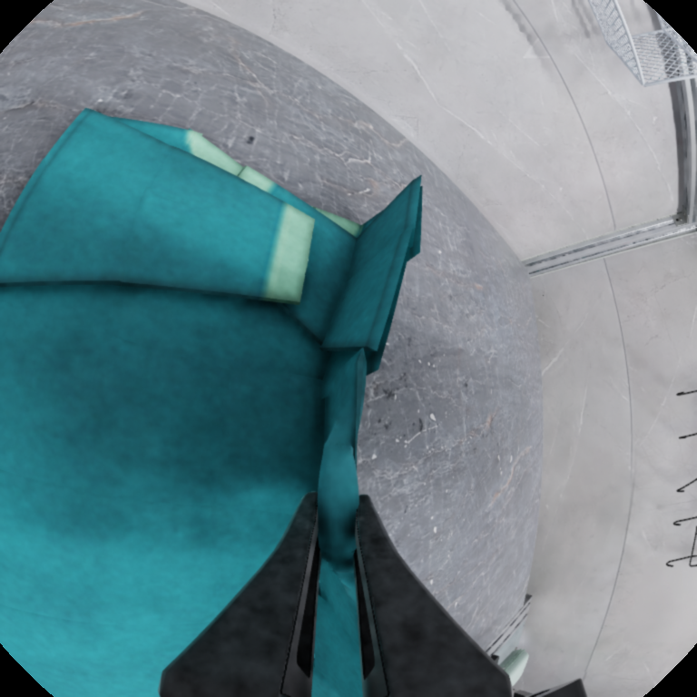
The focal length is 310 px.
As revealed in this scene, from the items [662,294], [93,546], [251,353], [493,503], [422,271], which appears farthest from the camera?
[662,294]

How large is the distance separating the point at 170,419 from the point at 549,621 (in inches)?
30.39

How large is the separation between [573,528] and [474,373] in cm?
45.5

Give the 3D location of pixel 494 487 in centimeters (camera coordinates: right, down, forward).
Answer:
(17.7, 16.9, 32.8)

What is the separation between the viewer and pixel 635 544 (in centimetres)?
32.1

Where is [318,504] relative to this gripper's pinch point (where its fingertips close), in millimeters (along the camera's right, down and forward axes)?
(-5, -5, -10)

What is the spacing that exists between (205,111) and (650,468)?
77.3 centimetres

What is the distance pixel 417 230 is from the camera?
154mm

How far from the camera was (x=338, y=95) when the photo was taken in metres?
0.261

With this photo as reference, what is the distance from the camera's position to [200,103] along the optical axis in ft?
0.513

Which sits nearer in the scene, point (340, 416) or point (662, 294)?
point (340, 416)

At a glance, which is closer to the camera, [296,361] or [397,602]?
[397,602]

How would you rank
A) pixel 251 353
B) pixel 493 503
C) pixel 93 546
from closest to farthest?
pixel 93 546, pixel 251 353, pixel 493 503

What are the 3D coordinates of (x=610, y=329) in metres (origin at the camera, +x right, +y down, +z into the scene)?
(0.522, -0.037, 0.475)

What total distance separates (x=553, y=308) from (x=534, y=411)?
266 millimetres

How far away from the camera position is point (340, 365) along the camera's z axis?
0.531 ft

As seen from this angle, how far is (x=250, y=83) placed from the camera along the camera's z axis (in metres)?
0.187

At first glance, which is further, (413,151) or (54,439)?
(413,151)

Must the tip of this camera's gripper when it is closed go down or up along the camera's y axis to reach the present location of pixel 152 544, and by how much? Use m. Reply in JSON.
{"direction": "down", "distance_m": 0.036}

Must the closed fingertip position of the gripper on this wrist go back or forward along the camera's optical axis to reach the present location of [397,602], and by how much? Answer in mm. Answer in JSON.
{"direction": "back", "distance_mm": 51}

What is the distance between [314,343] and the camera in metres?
0.186

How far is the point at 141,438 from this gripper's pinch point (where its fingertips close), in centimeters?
9.0

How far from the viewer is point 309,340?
0.184m

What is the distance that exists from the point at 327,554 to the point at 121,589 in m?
0.108

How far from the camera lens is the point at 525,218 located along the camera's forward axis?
497 mm

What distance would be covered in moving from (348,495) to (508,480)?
374mm

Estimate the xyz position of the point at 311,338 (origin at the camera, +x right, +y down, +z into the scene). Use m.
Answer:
(-0.022, -0.006, 0.185)
